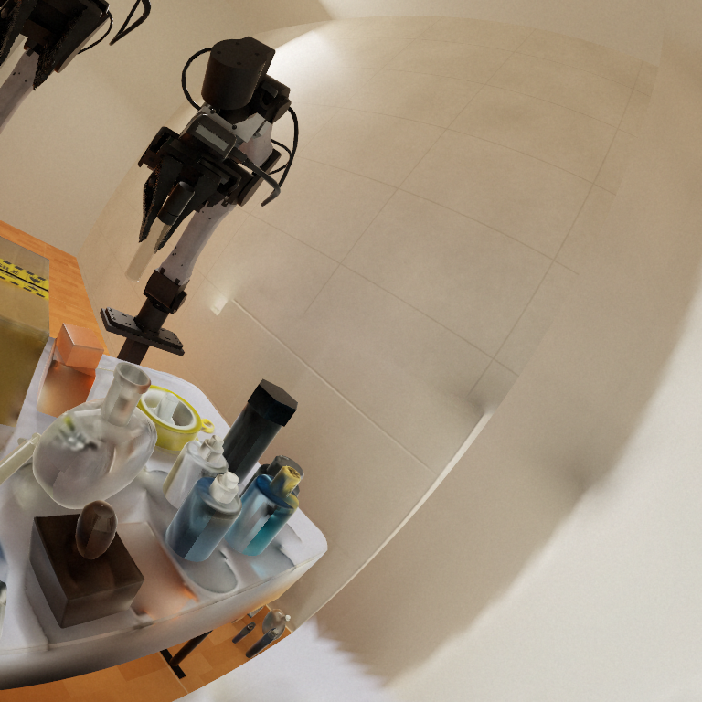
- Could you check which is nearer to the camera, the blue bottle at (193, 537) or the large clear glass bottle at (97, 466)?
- The large clear glass bottle
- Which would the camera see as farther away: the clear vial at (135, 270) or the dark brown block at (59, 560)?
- The clear vial
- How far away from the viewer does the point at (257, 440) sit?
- Around 45 centimetres
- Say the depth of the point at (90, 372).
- Around 31 centimetres
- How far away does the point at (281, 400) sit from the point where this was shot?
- Around 45 centimetres
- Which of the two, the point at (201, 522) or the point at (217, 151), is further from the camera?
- The point at (201, 522)
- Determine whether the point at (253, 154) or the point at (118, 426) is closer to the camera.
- The point at (118, 426)
